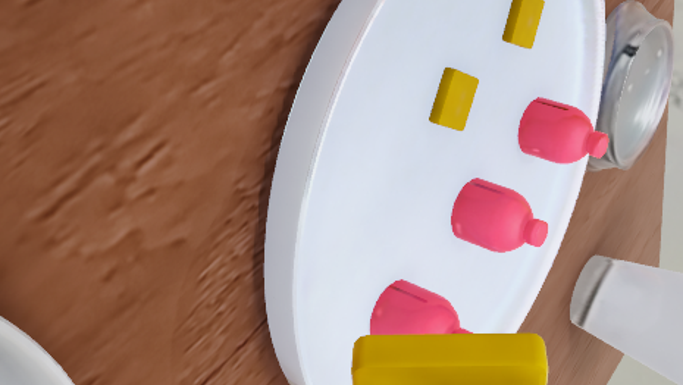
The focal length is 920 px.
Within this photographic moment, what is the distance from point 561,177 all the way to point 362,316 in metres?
0.171

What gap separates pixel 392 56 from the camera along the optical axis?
1.059ft

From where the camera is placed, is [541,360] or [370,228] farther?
[370,228]

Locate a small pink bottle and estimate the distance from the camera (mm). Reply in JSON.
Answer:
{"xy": [507, 219], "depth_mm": 381}

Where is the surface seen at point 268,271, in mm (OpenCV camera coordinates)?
(-24, 25, 310)

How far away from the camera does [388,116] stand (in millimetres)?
332

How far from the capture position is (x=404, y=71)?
33.2 centimetres

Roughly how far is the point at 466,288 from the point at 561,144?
0.264 feet

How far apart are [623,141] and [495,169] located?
0.145 m

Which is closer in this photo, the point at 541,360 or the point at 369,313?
the point at 541,360

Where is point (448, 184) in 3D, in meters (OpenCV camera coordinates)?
(0.045, -0.003, 0.385)

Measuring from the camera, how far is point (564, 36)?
0.435 m

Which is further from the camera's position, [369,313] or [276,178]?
[369,313]

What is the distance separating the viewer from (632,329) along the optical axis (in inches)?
22.07

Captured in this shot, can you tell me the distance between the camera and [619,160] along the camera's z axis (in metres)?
0.520

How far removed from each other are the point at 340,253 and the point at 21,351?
13.7 centimetres

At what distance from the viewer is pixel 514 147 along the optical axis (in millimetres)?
427

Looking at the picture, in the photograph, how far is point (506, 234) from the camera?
0.382 m
